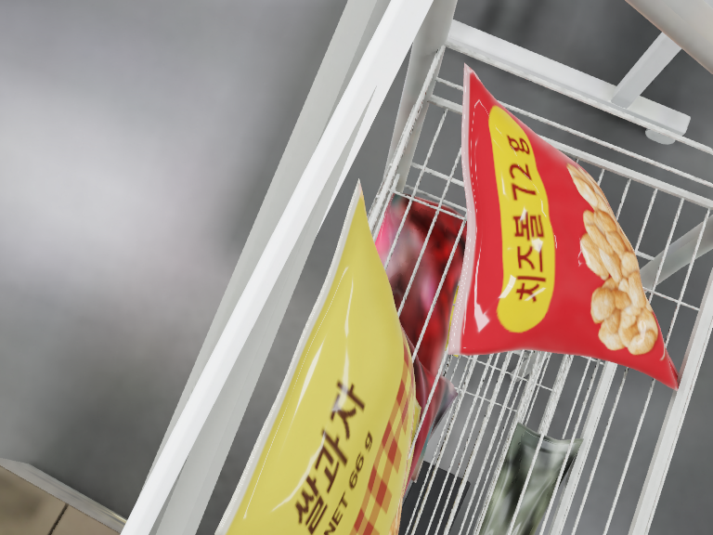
Of the yellow packet located at column 327, row 398 and the white wire rack located at column 208, row 402, the more remote from the camera is the yellow packet.
In camera coordinates, the red packet located at column 557, row 236 has a depth of 2.2 ft.
The image puts point column 55, row 239 at a depth of 5.6 ft.
Measured from the camera, point column 252, row 154 is 5.7 ft away.
The distance of the yellow packet located at column 327, row 398 from the white wire rack located at column 208, row 402 is about 0.9 ft.
By my estimate, point column 246, row 37 is 5.9 ft from the camera.
The image puts point column 680, row 518 at a depth of 5.5 ft.
